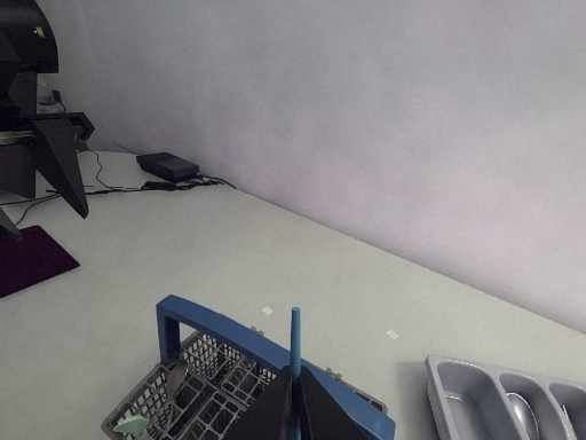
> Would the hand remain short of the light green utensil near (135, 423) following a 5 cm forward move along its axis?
yes
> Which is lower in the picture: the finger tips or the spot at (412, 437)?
In the picture, the spot at (412, 437) appears lower than the finger tips.
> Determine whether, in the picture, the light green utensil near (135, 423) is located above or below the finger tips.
The light green utensil near (135, 423) appears below the finger tips in the picture.
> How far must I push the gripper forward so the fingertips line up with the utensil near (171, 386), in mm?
I'd say 107 mm.
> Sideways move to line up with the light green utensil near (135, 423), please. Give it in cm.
Should be 14 cm left.
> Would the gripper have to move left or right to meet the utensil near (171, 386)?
The answer is left.
